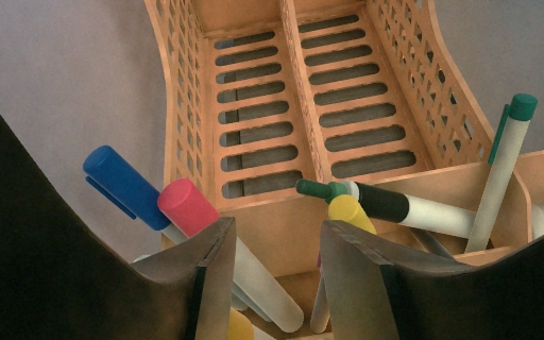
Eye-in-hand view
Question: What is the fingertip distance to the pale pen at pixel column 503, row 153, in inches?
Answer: 4 in.

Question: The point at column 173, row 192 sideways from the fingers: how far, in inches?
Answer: Left by 2 in.

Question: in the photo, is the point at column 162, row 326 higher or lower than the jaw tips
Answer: Lower.

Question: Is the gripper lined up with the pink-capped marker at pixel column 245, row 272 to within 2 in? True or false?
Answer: False.

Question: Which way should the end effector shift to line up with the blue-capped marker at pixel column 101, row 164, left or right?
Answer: Left.

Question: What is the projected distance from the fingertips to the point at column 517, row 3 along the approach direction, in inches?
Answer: 6 in.

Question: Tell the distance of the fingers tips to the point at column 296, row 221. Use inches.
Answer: 4 in.

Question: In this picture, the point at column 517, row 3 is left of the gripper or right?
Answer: Right.

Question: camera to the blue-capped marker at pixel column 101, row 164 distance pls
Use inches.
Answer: 6 in.

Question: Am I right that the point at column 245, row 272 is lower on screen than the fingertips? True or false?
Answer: True.

